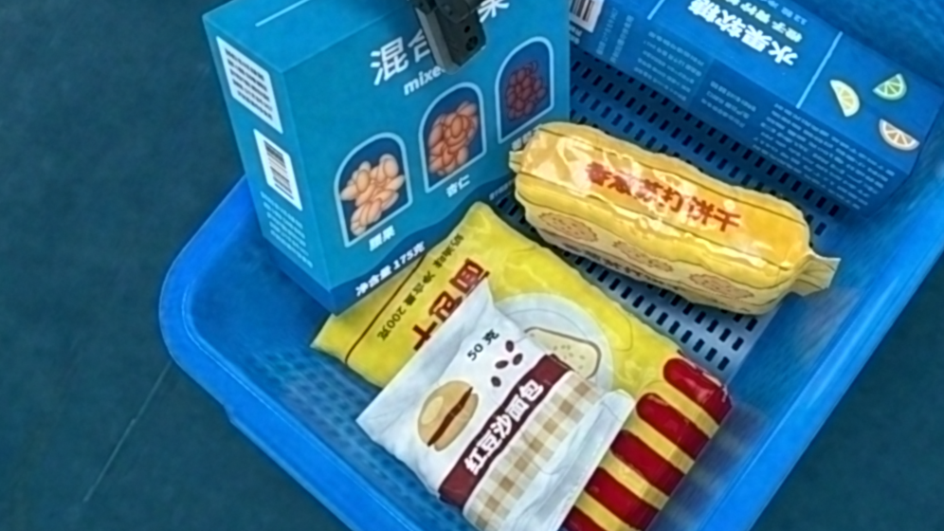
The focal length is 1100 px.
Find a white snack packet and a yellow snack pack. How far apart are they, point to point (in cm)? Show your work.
White snack packet: pixel (529, 468), depth ≈ 45.7 cm
Yellow snack pack: pixel (710, 263), depth ≈ 47.4 cm
Gap in the image plane ≈ 11.4 cm
Depth gap = 47.4 - 45.7 = 1.7 cm
Straight-line distance = sqrt(gap in the image plane^2 + depth gap^2) = sqrt(11.4^2 + 1.7^2) = 11.5 cm
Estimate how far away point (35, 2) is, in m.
0.671
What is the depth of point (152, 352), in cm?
59.4
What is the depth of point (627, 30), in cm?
52.4
